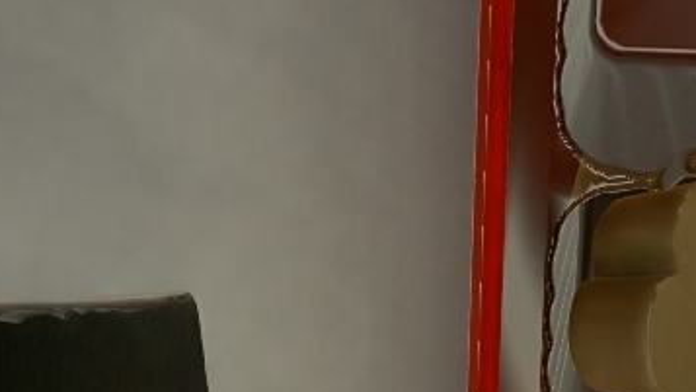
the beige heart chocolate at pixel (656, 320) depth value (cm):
17.8
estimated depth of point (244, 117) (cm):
21.0
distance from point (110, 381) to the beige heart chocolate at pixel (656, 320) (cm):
11.1
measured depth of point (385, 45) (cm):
20.5
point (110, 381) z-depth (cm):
7.9
